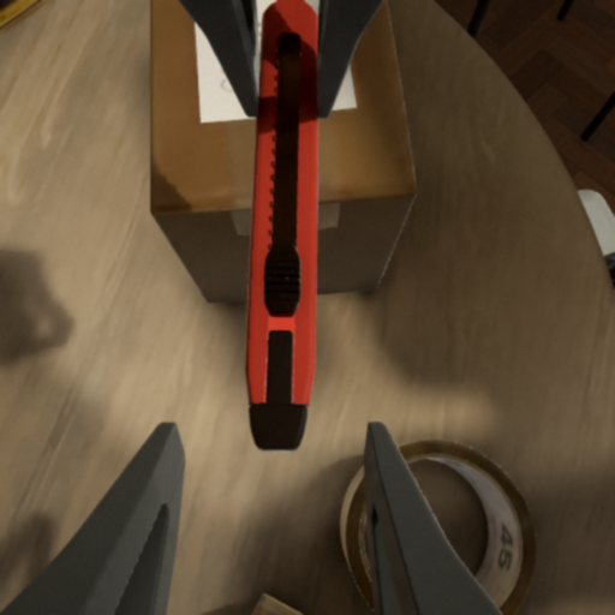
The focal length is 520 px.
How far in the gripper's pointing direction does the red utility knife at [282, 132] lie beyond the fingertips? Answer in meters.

0.076 m.

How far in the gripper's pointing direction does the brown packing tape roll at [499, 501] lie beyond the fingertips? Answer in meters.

0.068 m.

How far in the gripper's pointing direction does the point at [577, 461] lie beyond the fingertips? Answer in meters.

0.101 m.

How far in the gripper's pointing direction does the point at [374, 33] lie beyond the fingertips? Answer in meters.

0.196 m.

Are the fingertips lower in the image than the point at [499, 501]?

No.

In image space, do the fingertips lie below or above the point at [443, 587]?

Above.

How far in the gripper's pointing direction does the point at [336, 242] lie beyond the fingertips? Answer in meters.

0.146 m.

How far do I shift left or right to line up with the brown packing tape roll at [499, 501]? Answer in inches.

Right by 4.2 in.

